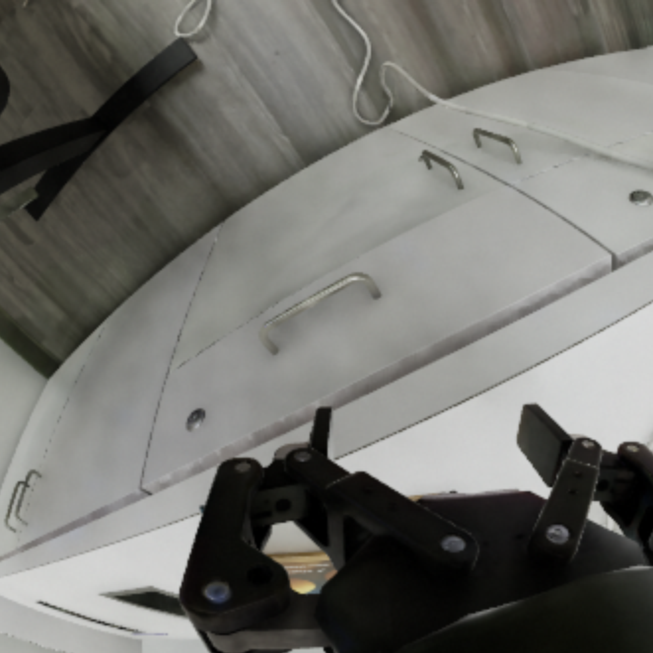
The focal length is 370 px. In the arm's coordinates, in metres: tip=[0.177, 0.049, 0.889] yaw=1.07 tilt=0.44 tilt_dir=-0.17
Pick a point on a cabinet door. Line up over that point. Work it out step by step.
Cabinet door: pixel (314, 245)
Spot straight below the gripper: (311, 143)
Gap right in the picture ≈ -0.033 m
Gap up in the picture ≈ -0.051 m
Picture right, in the arm's axes = (cos(yaw), sin(yaw)) = (cos(1.07), sin(1.07)) = (0.480, 0.877)
Picture up, in the arm's axes = (-sin(yaw), cos(yaw)) = (-0.877, 0.480)
Move = gap right × picture right + gap up × picture up = -0.033 × (0.480, 0.877) + (-0.051) × (-0.877, 0.480) = (0.029, -0.053) m
Target = tip + move = (0.177, 0.049) + (0.029, -0.053) = (0.206, -0.004) m
Length of the move = √(0.029² + (-0.053)²) = 0.060 m
Lined up already (within 0.02 m)? 0.060 ≥ 0.02, so no
